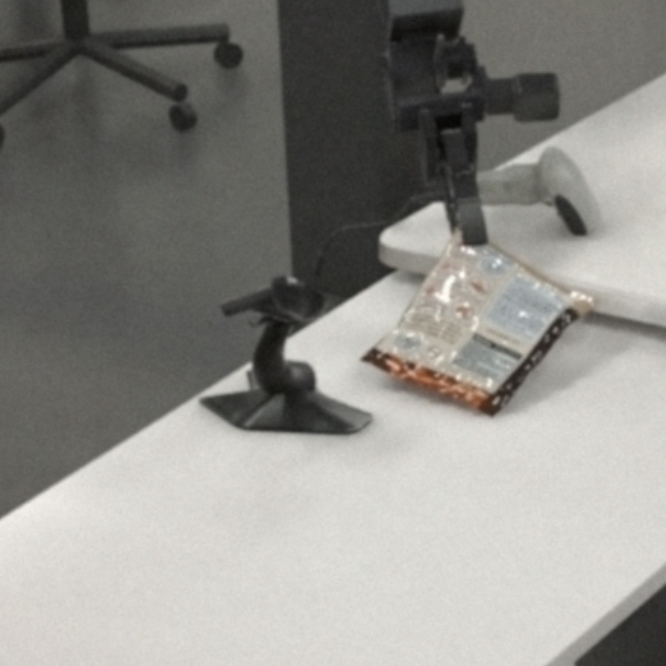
Input: What is the depth value of the snack bag near (451, 325)?
A. 3.12 m B. 2.14 m
Output: A. 3.12 m
Input: dist the snack bag near (451, 325) to the black scanner stand near (292, 404)?
A. 0.33 m B. 0.19 m
Output: B. 0.19 m
Input: Along the viewing direction, how far away is the point at (279, 640)?
A. 6.36 m B. 2.67 m C. 9.80 m D. 4.12 m
Output: B. 2.67 m
